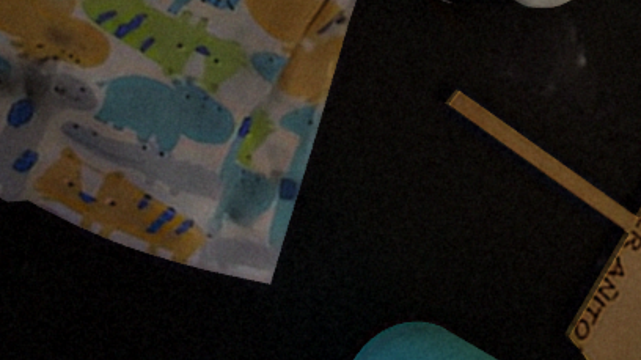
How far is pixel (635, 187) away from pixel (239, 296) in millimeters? 168 mm
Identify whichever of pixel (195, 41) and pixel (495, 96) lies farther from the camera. pixel (495, 96)
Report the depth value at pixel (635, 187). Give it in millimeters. 378 mm
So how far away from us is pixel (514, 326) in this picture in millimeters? 369 mm
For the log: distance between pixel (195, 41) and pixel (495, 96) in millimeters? 119 mm
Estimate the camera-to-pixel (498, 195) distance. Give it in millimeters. 355 mm
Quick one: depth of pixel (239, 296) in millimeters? 324 mm
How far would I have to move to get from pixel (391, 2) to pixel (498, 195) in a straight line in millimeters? 87 mm
